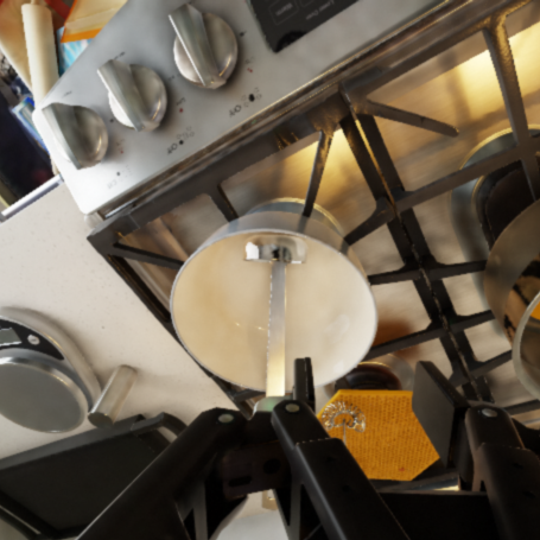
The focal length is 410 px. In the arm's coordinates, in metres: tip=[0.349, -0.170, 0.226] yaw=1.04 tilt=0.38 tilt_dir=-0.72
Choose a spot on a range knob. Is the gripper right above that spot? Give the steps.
Range knob: pixel (74, 124)
Going straight down, the gripper lands at: (340, 160)
Error right in the picture ~ -0.235 m
Error up in the picture ~ 0.039 m
Picture right, in the arm's axes = (cos(yaw), sin(yaw)) = (cos(1.04), sin(1.04)) = (0.506, 0.862)
Picture up, in the arm's axes = (-sin(yaw), cos(yaw)) = (-0.862, 0.506)
Move = error right * picture right + error up * picture up = -0.235 * (0.506, 0.862) + 0.039 * (-0.862, 0.506) = (-0.153, -0.183) m
New position = tip + move = (0.349, -0.170) + (-0.153, -0.183) = (0.196, -0.353) m
Distance to move = sqrt((-0.153)**2 + (-0.183)**2) = 0.239 m
Lined up (within 0.02 m)? 0.239 >= 0.02, so no
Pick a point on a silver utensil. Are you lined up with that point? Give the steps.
Silver utensil: pixel (256, 249)
Going straight down, the gripper lands at: (340, 160)
Error right in the picture ~ -0.067 m
Error up in the picture ~ -0.037 m
Picture right, in the arm's axes = (cos(yaw), sin(yaw)) = (cos(1.04), sin(1.04)) = (0.506, 0.862)
Picture up, in the arm's axes = (-sin(yaw), cos(yaw)) = (-0.862, 0.506)
Move = error right * picture right + error up * picture up = -0.067 * (0.506, 0.862) + (-0.037) * (-0.862, 0.506) = (-0.002, -0.076) m
New position = tip + move = (0.349, -0.170) + (-0.002, -0.076) = (0.347, -0.246) m
Distance to move = sqrt((-0.002)**2 + (-0.076)**2) = 0.076 m
Lined up (within 0.02 m)? 0.076 >= 0.02, so no
